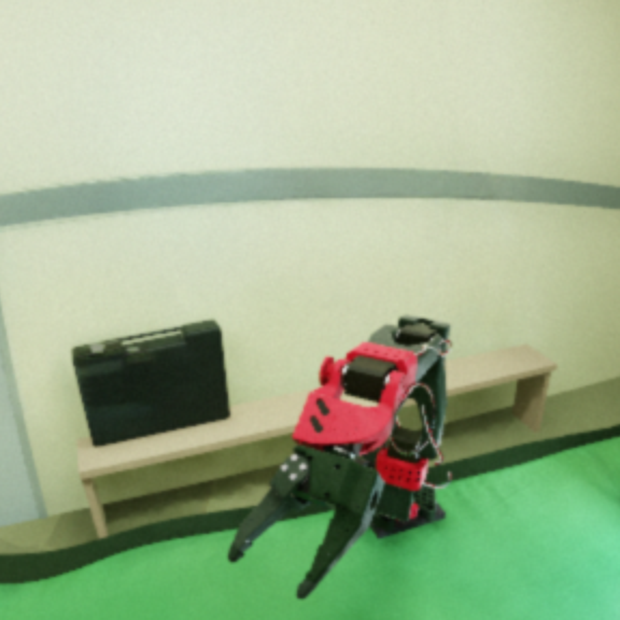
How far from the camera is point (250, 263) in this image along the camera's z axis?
68.73 inches

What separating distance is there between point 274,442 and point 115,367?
0.661m

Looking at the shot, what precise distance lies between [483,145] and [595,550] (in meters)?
1.530

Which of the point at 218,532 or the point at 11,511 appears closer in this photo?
the point at 218,532

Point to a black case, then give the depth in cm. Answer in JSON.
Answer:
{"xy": [196, 386], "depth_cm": 167.8}

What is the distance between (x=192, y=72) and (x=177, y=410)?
0.946 m

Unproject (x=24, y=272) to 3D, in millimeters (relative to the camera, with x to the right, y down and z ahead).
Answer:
(-760, -122, 1500)

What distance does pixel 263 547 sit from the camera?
0.647 metres

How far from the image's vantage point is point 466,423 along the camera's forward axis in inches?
88.66

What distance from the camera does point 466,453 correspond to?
2068mm

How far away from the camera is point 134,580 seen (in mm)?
591

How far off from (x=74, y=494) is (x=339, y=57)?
1572 millimetres

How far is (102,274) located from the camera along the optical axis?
62.52 inches

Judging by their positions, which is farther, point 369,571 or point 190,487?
point 190,487

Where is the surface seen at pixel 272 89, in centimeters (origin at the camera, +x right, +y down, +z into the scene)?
(-8.8, -61.3, 159.7)

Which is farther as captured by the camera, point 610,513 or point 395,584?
point 610,513

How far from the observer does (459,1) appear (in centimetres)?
170.2

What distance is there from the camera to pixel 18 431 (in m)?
1.626
